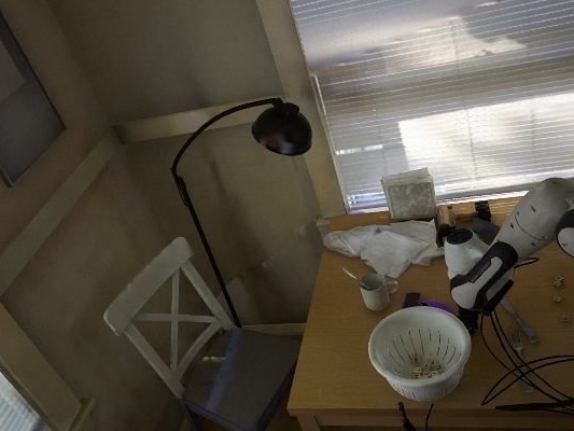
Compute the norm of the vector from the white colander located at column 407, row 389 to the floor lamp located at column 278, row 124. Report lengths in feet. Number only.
2.9
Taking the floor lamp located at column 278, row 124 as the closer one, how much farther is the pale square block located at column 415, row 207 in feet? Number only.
1.1
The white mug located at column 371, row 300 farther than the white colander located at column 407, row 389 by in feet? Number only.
1.1
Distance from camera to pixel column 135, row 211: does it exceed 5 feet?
Yes
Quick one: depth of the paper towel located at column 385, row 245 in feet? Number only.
6.6
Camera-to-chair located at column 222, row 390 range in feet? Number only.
7.0
